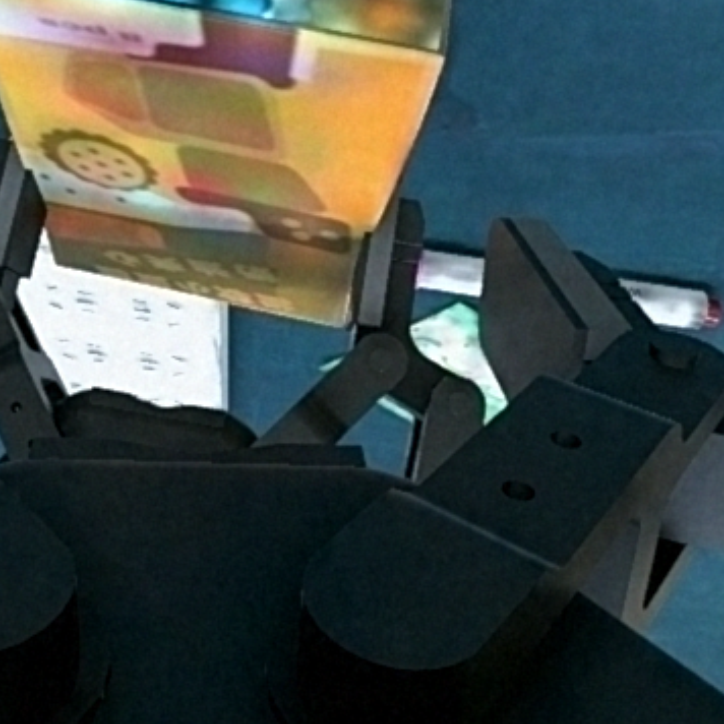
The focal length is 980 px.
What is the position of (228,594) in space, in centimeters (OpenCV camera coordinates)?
(-1.0, 1.7, 7.6)

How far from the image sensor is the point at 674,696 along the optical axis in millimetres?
74

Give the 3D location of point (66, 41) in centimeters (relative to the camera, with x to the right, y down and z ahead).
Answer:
(-5.4, -5.8, 16.9)

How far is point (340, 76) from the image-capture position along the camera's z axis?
16.9 centimetres

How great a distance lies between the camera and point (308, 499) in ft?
0.286

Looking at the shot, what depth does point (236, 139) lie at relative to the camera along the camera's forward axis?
19.5 centimetres

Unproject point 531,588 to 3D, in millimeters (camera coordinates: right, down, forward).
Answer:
(10, 14, 69)

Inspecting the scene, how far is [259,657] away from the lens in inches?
2.83

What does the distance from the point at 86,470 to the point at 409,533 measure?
0.031 metres

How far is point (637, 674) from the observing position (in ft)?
0.247

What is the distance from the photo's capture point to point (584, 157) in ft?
1.145

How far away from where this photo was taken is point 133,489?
8.5cm

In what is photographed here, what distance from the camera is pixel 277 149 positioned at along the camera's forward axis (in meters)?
0.196

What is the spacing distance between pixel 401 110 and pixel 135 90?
0.051 metres
